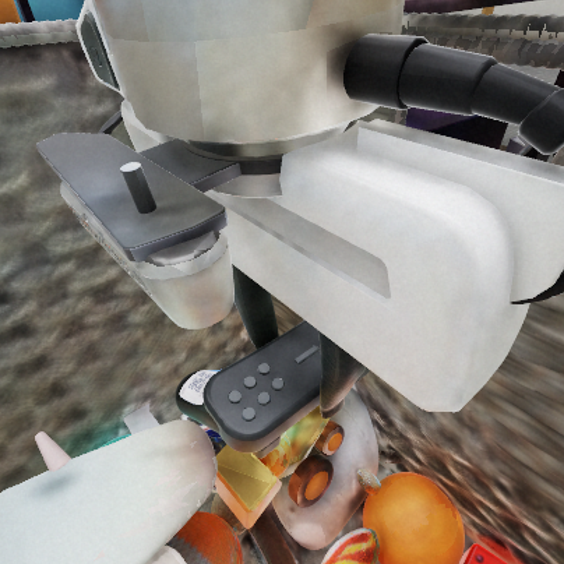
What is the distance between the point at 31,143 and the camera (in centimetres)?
21.6

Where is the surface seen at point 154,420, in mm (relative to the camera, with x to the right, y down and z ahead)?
(-125, 137, 332)

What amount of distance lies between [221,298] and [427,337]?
58 mm

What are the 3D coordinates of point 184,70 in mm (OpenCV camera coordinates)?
(-23, -49, 88)

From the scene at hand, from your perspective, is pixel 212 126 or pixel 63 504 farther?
pixel 63 504

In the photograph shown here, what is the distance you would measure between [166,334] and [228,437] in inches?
6.27

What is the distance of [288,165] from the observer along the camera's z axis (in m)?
0.110

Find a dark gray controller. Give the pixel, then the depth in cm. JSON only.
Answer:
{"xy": [258, 412], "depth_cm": 20.3}

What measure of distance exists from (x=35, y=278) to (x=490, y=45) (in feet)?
0.961

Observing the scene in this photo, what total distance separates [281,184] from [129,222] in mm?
49

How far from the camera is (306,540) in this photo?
0.273m

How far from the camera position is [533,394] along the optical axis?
21.4 centimetres

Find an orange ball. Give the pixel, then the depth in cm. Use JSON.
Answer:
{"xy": [416, 554], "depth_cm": 23.9}

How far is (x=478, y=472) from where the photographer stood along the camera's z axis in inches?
10.51

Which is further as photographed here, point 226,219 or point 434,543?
point 434,543

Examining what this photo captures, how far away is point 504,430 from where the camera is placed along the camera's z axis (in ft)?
0.782

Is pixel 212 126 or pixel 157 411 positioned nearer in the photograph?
pixel 212 126

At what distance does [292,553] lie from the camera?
0.963ft

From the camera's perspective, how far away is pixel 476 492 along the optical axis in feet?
0.888
